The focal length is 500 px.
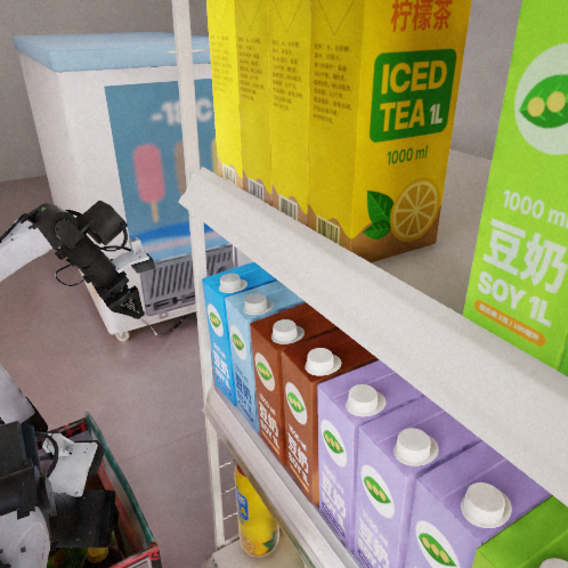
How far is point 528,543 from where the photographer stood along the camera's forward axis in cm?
33.7

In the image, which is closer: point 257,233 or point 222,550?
point 257,233

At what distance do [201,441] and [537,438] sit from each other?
3.865 ft

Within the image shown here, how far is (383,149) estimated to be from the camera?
365mm

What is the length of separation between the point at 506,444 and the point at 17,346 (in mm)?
1779

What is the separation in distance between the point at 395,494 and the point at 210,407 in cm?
39.9

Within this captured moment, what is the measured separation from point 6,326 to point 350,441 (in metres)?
1.731

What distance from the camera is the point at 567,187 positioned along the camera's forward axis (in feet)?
0.753

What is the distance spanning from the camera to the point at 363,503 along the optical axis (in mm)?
470

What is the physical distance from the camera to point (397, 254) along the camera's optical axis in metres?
0.420

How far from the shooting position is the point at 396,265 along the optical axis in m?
0.406

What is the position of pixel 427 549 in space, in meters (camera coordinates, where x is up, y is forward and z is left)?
(-0.210, 0.400, -0.113)

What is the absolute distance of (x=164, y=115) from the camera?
1441 mm

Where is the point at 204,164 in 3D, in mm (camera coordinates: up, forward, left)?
(369, 1563, 246)

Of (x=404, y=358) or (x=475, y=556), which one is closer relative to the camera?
(x=404, y=358)

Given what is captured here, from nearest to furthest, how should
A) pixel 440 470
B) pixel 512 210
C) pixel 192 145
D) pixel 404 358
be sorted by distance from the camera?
1. pixel 512 210
2. pixel 404 358
3. pixel 440 470
4. pixel 192 145

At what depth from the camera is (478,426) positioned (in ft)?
0.890
